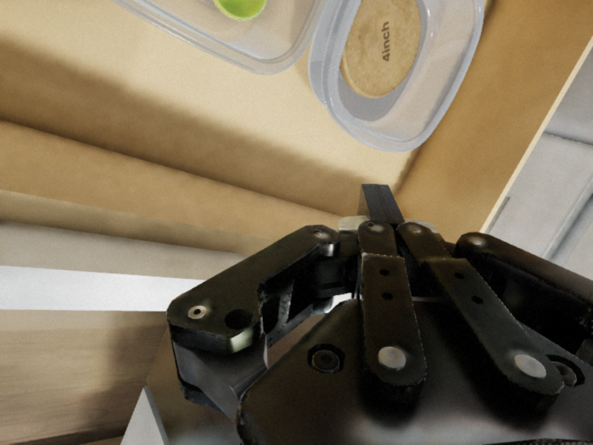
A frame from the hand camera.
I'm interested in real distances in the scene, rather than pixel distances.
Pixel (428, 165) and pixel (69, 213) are 39cm apart.
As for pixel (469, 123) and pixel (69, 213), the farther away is pixel (469, 123).
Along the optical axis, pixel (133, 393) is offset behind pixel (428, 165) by 88cm.
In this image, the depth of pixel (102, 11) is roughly 23cm.
